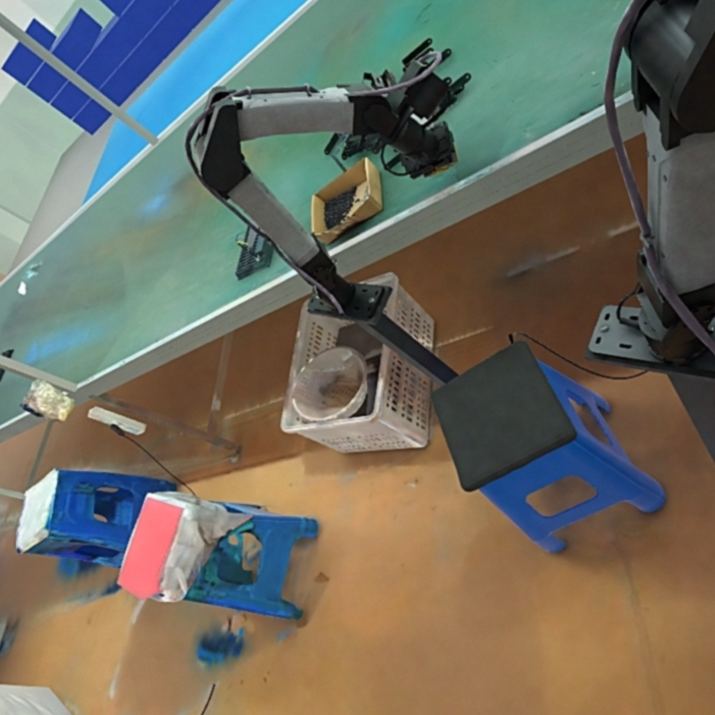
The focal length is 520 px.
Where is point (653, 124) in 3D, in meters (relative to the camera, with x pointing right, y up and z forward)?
(0.221, 0.173, 0.391)

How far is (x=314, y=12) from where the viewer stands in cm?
189.7

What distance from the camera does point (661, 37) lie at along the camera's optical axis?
339mm

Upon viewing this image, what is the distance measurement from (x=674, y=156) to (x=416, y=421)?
1352 mm

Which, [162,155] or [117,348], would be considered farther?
[162,155]

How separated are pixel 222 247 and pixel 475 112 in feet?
2.729

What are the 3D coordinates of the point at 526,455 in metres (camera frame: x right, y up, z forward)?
(0.316, -0.183, 0.965)

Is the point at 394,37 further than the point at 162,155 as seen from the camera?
No

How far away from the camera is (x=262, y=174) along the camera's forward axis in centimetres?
160.2

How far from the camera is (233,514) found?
160.1 centimetres

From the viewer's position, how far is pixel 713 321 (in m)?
0.611

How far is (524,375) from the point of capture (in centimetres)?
103.6

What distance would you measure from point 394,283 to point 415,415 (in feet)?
1.439

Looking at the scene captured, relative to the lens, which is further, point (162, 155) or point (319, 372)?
point (162, 155)

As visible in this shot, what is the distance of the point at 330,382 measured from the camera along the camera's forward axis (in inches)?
70.75

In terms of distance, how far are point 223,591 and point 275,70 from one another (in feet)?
5.881

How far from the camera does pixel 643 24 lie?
1.165 feet
